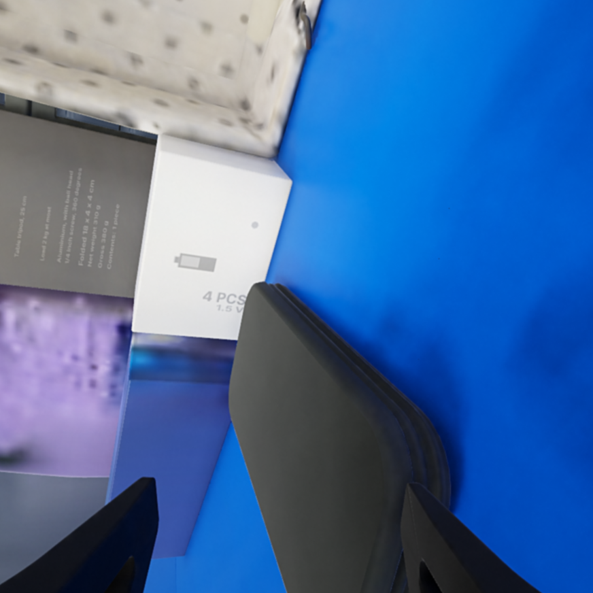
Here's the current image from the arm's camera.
depth check: pixel (133, 174) vs pixel (198, 184), which is farther
pixel (133, 174)

dist pixel (140, 502) to the white carton at (192, 217)? (in inches) Round it. Leave out the unit.
9

So how far away from us is the white carton at (192, 217) in this picture? (in inches) Round it. Leave out the unit.
12

Which has the larger distance to the camera, pixel (140, 502) or pixel (175, 129)?
pixel (175, 129)

